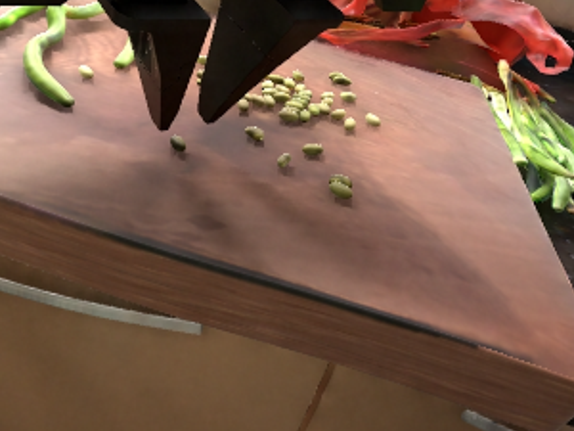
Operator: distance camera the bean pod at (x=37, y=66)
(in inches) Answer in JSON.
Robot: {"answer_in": 9}
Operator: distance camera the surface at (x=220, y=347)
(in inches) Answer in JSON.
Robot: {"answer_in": 11}
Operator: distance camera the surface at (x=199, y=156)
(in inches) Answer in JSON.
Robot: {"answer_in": 9}
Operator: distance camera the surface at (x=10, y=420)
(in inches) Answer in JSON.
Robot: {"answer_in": 16}
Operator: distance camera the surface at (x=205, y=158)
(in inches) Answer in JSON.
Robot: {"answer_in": 9}
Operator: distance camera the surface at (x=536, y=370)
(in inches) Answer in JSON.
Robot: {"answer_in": 6}
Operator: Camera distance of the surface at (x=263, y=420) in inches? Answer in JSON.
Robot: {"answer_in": 12}
